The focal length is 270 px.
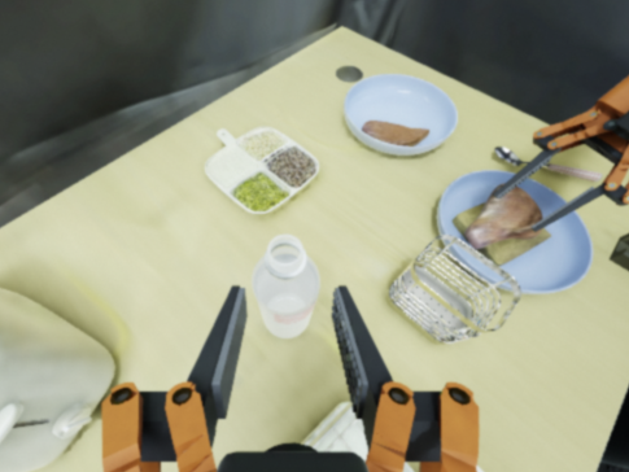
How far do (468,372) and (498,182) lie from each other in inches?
12.64

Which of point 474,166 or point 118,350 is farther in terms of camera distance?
point 474,166

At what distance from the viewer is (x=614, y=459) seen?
44.8 centimetres

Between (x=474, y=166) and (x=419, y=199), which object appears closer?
(x=419, y=199)

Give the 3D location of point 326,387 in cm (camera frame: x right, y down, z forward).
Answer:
(1.2, 18.7, 32.4)

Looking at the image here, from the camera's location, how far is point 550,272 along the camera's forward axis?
0.43m

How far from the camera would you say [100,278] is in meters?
0.36

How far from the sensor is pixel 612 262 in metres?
0.46

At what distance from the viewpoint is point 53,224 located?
39.8 centimetres

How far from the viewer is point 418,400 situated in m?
0.09

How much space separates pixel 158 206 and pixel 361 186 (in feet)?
1.14

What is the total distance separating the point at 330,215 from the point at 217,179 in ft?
0.66

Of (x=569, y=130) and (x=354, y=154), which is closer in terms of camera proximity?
(x=569, y=130)

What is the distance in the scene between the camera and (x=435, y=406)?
0.286 feet

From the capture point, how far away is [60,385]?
21.9 cm

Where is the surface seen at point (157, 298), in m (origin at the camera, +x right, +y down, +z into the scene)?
(-0.224, 0.089, 0.356)

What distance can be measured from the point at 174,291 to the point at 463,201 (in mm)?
482

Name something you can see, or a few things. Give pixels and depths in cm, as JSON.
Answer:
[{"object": "metal wire basket", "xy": [426, 298], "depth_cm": 38.3}, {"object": "bottle", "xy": [291, 272], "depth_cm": 19.9}, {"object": "white divided dish", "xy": [292, 191], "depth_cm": 45.0}, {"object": "blue plate", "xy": [383, 97], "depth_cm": 61.6}]
